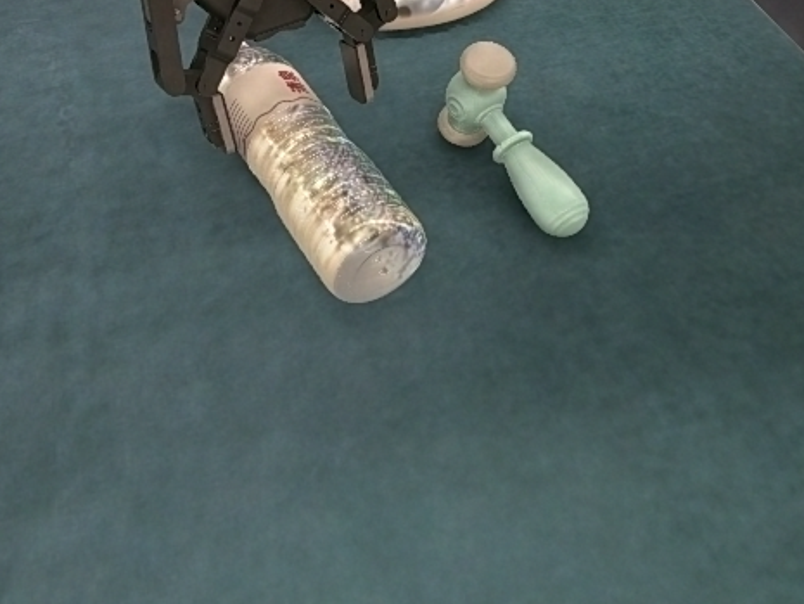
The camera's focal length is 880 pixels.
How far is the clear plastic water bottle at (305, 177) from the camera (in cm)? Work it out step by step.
Real span ≈ 5.8 cm
Endpoints: (273, 203), (351, 142)
Span in pixels = √((351 - 273)² + (203 - 142)²) = 99 px
Distance = focal length · real span / span in pixels = 880 · 5.8 / 99 = 51.6 cm
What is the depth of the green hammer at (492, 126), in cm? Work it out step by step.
Real span ≈ 11.5 cm
Endpoints: (459, 61), (548, 233)
Span in pixels = √((548 - 459)² + (233 - 61)²) = 194 px
Distance = focal length · real span / span in pixels = 880 · 11.5 / 194 = 52.2 cm
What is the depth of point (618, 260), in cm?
51.2
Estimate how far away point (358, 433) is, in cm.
44.4
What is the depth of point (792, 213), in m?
0.531
